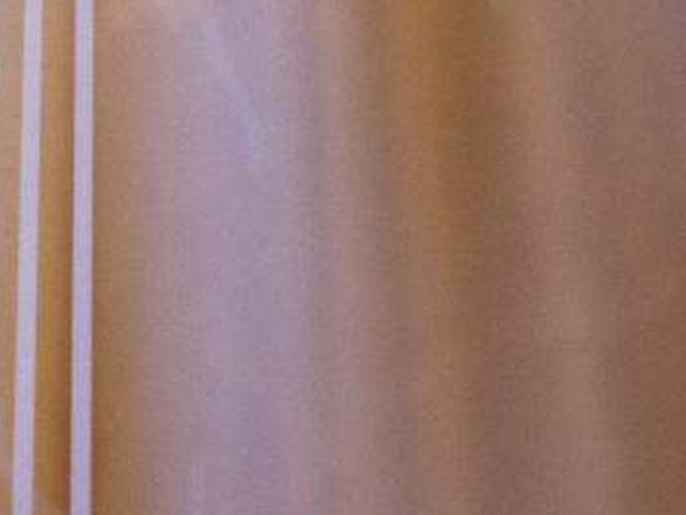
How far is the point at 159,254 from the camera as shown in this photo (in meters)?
0.094

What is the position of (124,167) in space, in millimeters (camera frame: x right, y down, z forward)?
(-16, -7, 96)

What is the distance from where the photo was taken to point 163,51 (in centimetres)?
9.9

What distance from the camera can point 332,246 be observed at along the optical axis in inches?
3.68

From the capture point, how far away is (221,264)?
0.306 feet

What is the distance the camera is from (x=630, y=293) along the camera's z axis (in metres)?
0.095

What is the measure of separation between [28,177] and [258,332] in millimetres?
22

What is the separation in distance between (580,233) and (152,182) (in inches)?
1.24

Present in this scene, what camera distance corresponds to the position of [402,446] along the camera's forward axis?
0.089 meters

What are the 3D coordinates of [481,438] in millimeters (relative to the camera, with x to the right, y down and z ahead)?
(9, 12, 90)

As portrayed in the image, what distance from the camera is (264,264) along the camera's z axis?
0.306 feet

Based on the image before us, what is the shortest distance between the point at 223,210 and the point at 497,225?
0.020 metres

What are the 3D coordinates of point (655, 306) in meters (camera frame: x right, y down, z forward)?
(0.022, 0.004, 0.095)

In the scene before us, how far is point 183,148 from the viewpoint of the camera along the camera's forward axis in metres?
0.096

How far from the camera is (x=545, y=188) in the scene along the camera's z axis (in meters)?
0.096

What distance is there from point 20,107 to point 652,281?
0.049 meters
